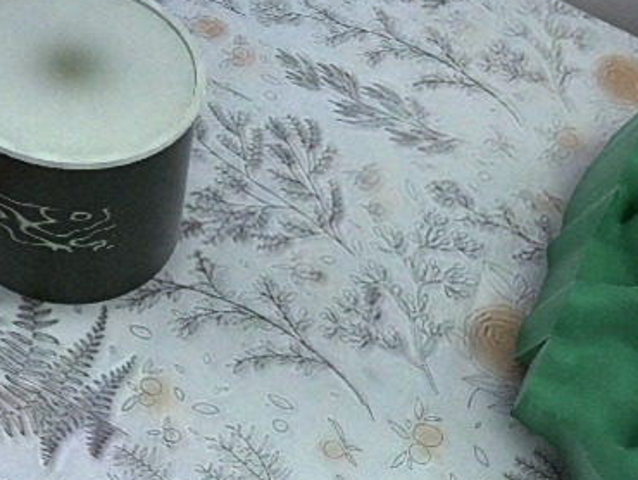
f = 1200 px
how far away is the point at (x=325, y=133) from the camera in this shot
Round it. Maybe 61 centimetres.
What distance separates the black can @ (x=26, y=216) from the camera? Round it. Estimated at 47 centimetres.
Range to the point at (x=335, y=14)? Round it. About 66 centimetres.
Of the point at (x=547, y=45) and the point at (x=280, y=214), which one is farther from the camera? I think the point at (x=547, y=45).
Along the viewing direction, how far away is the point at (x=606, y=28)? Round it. Looks like 70 centimetres.
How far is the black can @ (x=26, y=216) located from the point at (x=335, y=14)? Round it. Somewhere around 26 centimetres.
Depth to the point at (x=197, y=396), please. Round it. 50 centimetres.
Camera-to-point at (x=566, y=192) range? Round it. Roughly 61 centimetres.
